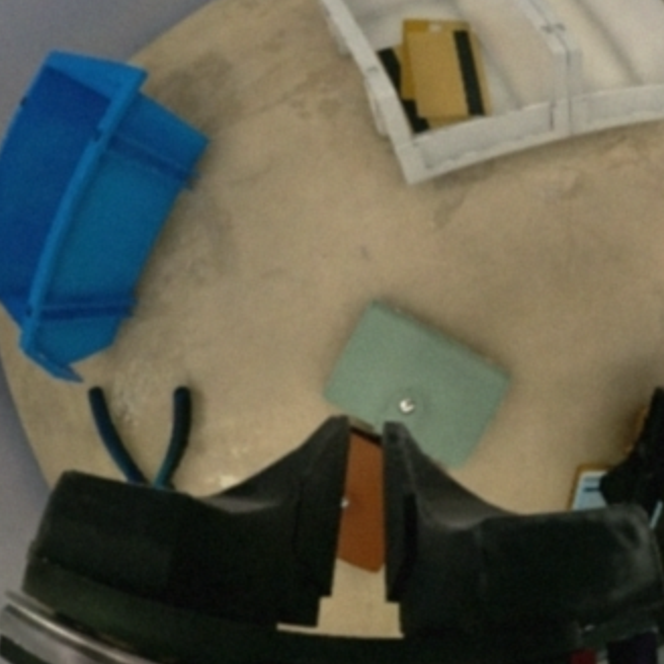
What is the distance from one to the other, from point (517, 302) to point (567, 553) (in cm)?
24.2

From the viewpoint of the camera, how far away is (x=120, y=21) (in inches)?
10.35

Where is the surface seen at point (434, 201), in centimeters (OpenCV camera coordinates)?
(6.9, -9.2, 25.1)

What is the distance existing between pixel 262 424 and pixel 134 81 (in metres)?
0.258

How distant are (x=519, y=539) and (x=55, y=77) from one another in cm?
39.6

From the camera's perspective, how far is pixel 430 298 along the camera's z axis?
0.256 m

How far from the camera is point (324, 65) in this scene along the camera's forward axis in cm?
26.2

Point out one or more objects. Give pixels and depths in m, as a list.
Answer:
- green card holder (460, 409): 0.228 m
- blue plastic bin (67, 286): 0.233 m
- gold card (442, 51): 0.231 m

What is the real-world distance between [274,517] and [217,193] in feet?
0.922

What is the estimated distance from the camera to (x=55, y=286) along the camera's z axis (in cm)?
22.2

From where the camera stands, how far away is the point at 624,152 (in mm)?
212

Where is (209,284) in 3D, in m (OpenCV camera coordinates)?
(-0.098, -0.038, 0.293)

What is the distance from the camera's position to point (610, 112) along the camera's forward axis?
0.602 ft

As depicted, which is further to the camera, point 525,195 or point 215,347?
point 215,347

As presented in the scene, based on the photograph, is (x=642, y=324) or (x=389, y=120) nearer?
(x=389, y=120)

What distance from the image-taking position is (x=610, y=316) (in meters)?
0.225

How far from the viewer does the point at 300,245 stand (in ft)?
0.900
